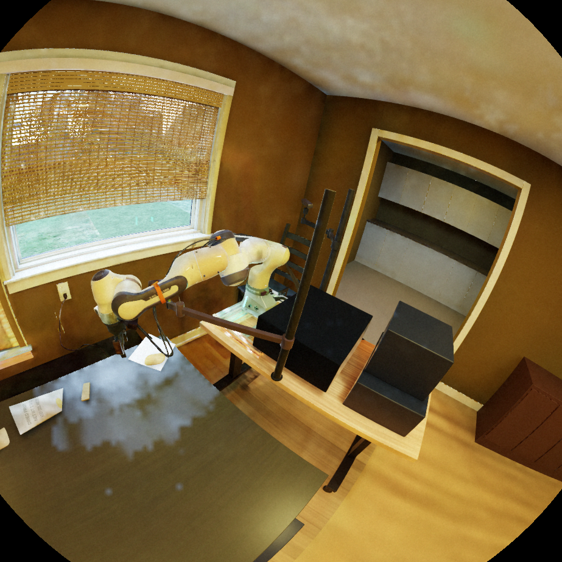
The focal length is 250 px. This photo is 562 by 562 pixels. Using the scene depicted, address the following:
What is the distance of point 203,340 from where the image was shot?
2138mm

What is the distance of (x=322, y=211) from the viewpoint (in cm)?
67.5

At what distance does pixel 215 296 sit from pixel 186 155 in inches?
48.56

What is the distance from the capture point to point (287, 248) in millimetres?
1184

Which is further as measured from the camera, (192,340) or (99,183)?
(192,340)

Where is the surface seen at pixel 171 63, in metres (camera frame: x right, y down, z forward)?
(-0.608, -1.203, 0.875)

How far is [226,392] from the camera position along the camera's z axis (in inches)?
67.17

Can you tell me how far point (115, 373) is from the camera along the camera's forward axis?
0.825 meters

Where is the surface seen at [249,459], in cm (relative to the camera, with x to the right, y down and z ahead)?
(-10.4, 61.2, 68.2)

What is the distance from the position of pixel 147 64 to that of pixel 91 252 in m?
1.117

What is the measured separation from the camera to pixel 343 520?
0.940 metres

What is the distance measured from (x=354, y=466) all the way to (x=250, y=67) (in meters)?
2.876

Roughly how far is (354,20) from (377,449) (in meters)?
2.627

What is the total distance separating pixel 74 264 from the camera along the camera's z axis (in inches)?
39.80

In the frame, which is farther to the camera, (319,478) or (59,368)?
(59,368)

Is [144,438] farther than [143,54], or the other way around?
[143,54]

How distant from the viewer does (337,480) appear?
3.596 ft
